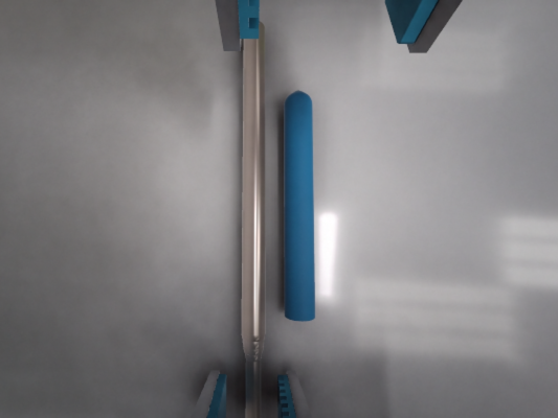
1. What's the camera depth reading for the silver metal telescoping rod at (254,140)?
about 10.9 centimeters
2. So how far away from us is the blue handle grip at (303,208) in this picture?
about 10.5 centimeters
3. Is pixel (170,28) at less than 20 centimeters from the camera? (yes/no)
yes
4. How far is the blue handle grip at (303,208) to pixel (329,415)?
about 8.6 centimeters
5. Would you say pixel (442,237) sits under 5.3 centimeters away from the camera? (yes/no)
no
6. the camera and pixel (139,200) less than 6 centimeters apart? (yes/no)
no
